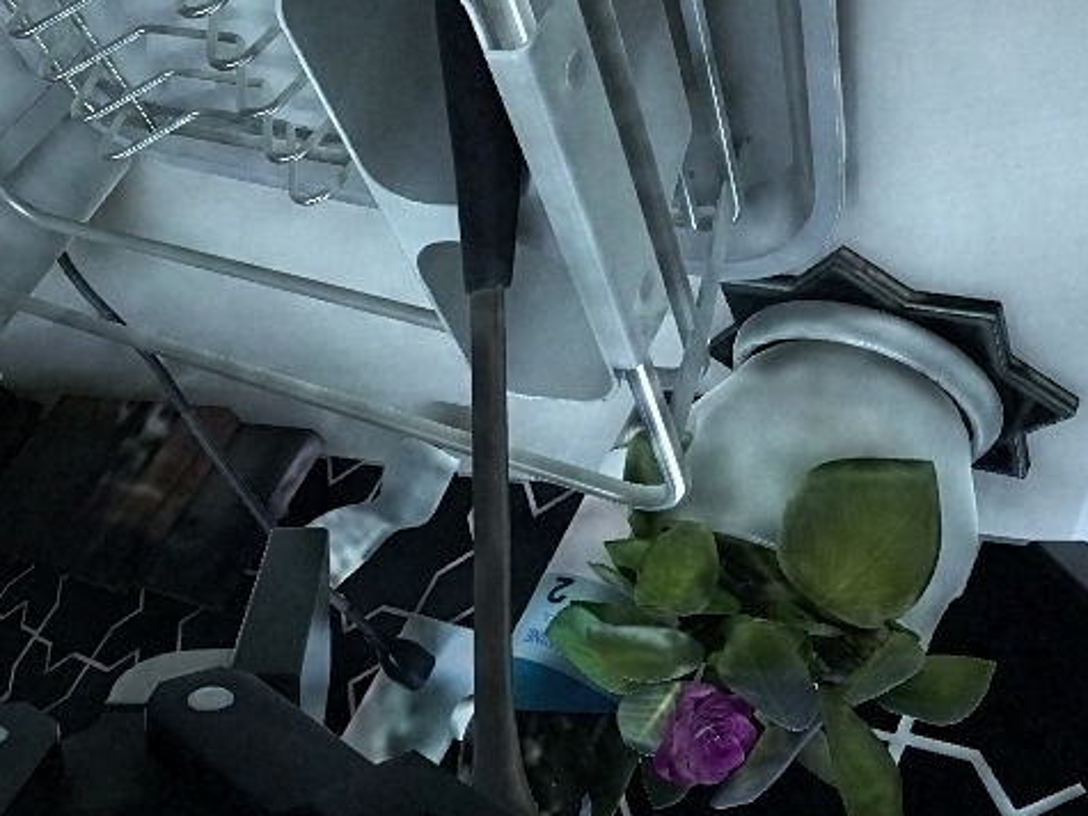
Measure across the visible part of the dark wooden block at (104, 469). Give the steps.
Physical span ~ 16.6 cm
Endpoints: (41, 565), (150, 401)
Span in the image = sqrt((150 - 41)**2 + (565 - 401)**2) = 197 px
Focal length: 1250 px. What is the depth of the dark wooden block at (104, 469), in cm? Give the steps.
Distance from the camera = focal length * physical span / span in the image = 1250 * 16.6 / 197 = 105.3 cm
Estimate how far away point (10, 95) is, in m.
0.620
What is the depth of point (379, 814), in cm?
9.0
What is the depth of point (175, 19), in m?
0.544
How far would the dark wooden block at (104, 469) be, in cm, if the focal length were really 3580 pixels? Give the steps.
Distance from the camera = focal length * physical span / span in the image = 3580 * 16.6 / 197 = 301.7 cm
